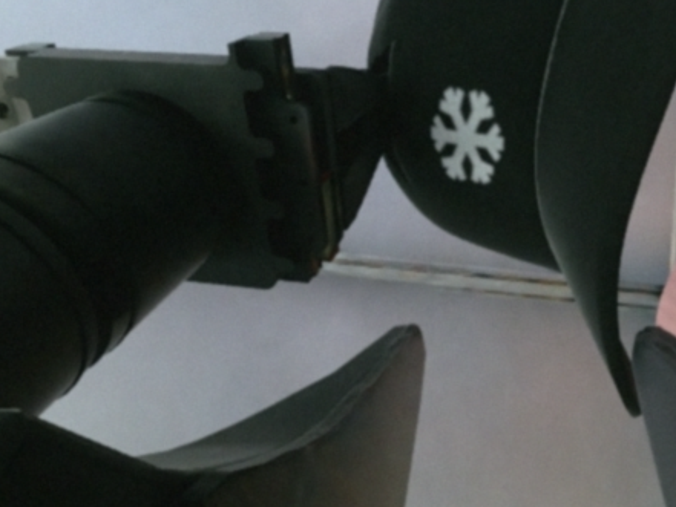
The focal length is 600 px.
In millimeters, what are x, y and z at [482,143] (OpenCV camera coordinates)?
(50, -38, 198)

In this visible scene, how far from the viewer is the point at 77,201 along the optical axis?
0.477 ft

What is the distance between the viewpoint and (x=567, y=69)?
0.509ft

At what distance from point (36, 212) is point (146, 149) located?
0.102 feet

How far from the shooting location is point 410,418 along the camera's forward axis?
0.135m

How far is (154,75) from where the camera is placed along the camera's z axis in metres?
0.178

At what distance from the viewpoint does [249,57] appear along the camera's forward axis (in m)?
0.170

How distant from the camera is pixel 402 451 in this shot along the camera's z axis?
0.421 feet

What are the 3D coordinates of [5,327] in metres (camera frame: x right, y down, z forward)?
(-0.057, 0.011, 0.129)

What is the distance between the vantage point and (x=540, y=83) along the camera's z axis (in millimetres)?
177

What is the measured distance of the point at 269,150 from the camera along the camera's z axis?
17.8cm

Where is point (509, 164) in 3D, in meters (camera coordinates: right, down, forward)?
(0.060, -0.031, 0.196)

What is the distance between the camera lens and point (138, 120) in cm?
17.0

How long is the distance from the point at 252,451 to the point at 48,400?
0.083m
